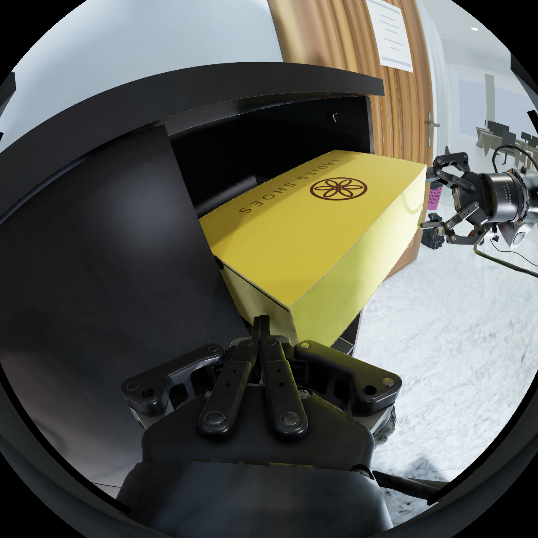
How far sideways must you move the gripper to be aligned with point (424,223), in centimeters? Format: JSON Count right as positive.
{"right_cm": 22.5}
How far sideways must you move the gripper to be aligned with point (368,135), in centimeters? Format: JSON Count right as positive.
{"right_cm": 16.0}
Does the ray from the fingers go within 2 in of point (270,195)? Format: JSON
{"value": false}
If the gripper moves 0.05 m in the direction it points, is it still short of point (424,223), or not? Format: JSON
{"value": true}
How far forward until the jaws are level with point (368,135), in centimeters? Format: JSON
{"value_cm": 17.1}
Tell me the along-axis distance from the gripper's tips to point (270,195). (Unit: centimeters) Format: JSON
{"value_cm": 9.8}
